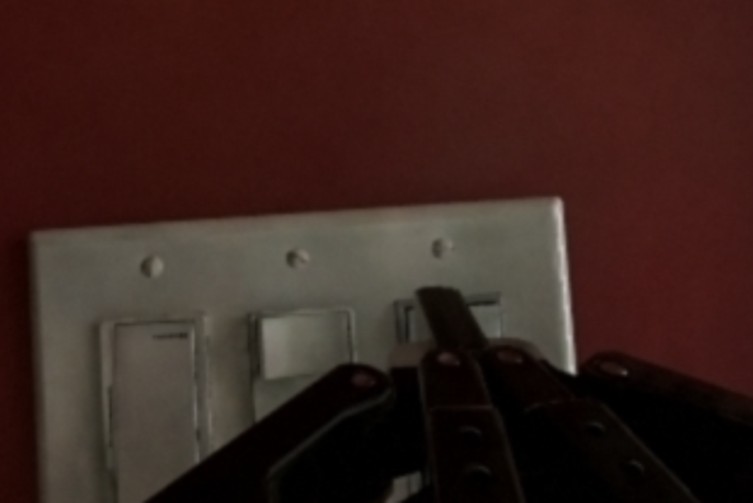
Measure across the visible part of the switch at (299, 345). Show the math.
Physical size ≈ 2.7 cm
Opposite edges: (257, 349), (346, 341)
Apparent size = √((346 − 257)² + (349 − 341)²) = 89 px
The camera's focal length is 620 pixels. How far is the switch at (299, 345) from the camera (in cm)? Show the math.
Depth = focal length × physical size / apparent size = 620 × 2.7 / 89 = 18.8 cm
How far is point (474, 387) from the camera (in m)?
0.115
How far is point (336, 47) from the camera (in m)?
0.203
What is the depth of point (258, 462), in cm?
9.9
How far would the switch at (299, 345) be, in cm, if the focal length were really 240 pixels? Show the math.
Depth = focal length × physical size / apparent size = 240 × 2.7 / 89 = 7.3 cm
